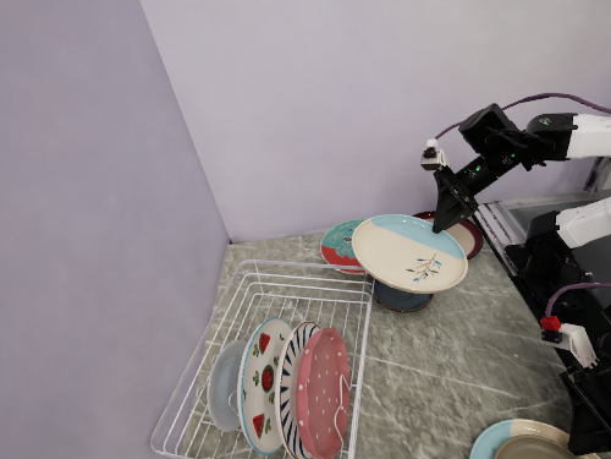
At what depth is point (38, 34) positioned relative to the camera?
42.2 cm

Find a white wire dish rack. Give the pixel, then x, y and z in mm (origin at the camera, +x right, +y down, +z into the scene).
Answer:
[353, 429], at (73, 303, 535)

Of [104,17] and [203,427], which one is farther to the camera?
[203,427]

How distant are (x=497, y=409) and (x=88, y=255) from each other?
68.8 cm

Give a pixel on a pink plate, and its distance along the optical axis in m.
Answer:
(328,362), 0.598 m

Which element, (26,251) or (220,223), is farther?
(220,223)

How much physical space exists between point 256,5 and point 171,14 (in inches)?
6.65

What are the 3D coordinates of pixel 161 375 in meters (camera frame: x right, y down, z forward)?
(-0.244, 0.247, 0.596)

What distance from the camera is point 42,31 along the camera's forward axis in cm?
42.9

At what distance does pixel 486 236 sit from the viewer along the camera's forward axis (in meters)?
0.927

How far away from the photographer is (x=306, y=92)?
31.87 inches

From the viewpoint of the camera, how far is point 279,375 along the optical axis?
489 mm

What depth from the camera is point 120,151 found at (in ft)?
1.838

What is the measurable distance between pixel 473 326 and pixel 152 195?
686 millimetres

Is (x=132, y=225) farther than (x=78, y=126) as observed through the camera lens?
Yes

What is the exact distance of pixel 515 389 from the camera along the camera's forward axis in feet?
2.049

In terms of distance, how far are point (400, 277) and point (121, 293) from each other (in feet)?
1.447

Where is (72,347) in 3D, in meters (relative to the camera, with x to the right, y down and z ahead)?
(-0.276, 0.139, 0.415)

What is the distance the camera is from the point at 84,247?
456mm
